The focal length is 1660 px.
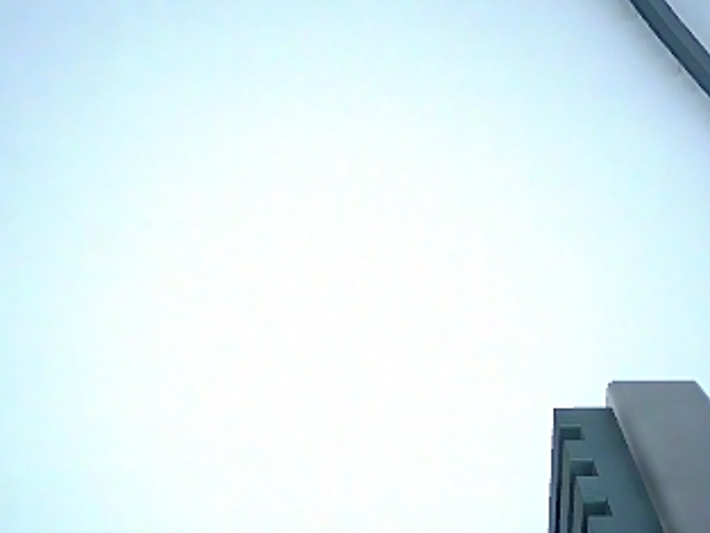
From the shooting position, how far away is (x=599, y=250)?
0.601 ft

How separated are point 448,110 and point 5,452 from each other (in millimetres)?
64

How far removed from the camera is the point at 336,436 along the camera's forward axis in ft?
0.619

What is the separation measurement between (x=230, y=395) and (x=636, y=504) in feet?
0.384

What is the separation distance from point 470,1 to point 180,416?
5.7 centimetres

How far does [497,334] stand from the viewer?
0.609 feet

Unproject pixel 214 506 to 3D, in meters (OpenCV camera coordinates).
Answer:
(-0.016, 0.028, 0.191)

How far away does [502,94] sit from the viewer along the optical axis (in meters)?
0.180

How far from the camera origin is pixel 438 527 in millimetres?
191

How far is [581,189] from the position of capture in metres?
0.182

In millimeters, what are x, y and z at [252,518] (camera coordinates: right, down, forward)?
(-12, 29, 191)

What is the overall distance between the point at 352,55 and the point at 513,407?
43 millimetres

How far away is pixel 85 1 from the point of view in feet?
0.586

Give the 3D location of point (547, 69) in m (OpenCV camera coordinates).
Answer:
(0.021, -0.021, 0.179)

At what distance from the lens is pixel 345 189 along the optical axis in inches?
7.18

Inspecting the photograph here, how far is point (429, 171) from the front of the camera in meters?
0.182

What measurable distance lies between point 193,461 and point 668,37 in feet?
0.232

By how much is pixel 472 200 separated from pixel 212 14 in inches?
1.36
